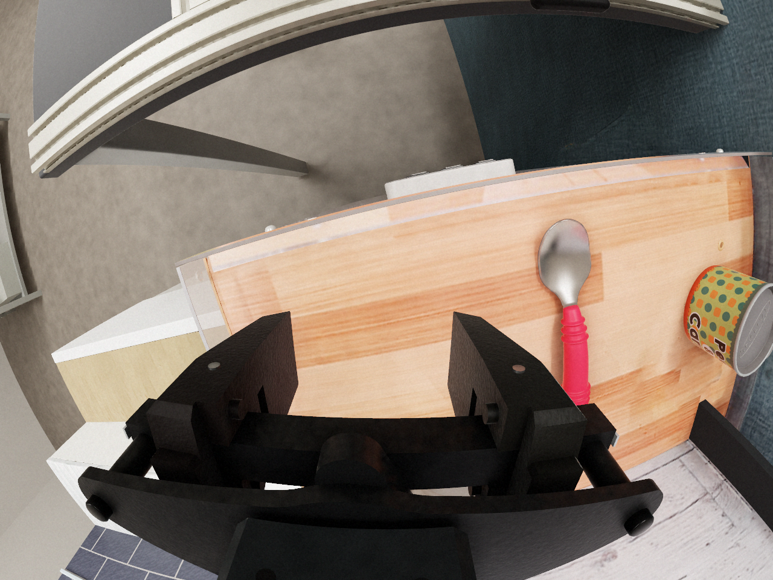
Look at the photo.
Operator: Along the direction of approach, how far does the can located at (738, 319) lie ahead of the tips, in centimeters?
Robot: 3.6
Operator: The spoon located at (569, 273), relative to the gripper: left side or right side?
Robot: right
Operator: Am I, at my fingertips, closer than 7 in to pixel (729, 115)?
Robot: No.
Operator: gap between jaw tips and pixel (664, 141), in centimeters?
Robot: 38.9
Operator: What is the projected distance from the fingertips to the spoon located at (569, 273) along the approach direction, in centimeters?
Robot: 8.8
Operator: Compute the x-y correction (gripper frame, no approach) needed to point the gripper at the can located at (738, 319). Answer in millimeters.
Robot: right 230 and down 12
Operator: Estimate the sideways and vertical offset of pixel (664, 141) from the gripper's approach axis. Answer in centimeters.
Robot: right 30.4 and up 12.3
